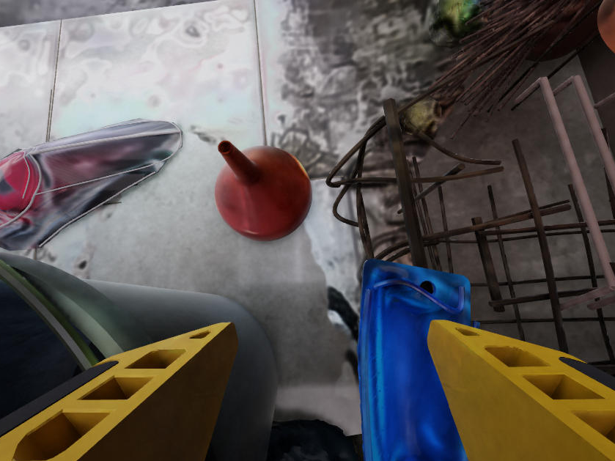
What's the z-distance of the red funnel from the camera?
a: 28.9 cm
b: 17.8 cm
Answer:
a: 28.9 cm
What left-right and up-down translation of the end effector aligns it with the red funnel, leaving depth alone?
a: 8.6 cm left, 1.4 cm up
b: 8.6 cm right, 1.4 cm up
Answer:
a: 8.6 cm left, 1.4 cm up
Next target pixel (243, 366): what gripper-frame move gets the fingertips there?
a: 7.4 cm right, 11.3 cm down, 6.5 cm forward
b: 7.4 cm left, 11.3 cm down, 6.5 cm forward
c: 7.4 cm right, 11.3 cm up, 6.5 cm forward
d: 7.4 cm left, 11.3 cm up, 6.5 cm forward
Answer:
b: 7.4 cm left, 11.3 cm down, 6.5 cm forward
Compute the displacement from the fingertips to pixel (259, 382) in the end-effector frame.
a: 6.6 cm right, 14.4 cm up, 7.0 cm forward
b: 6.6 cm left, 14.4 cm up, 7.0 cm forward
c: 6.6 cm left, 14.4 cm down, 7.0 cm forward
d: 6.6 cm right, 14.4 cm down, 7.0 cm forward
Answer:
c: 6.6 cm left, 14.4 cm down, 7.0 cm forward
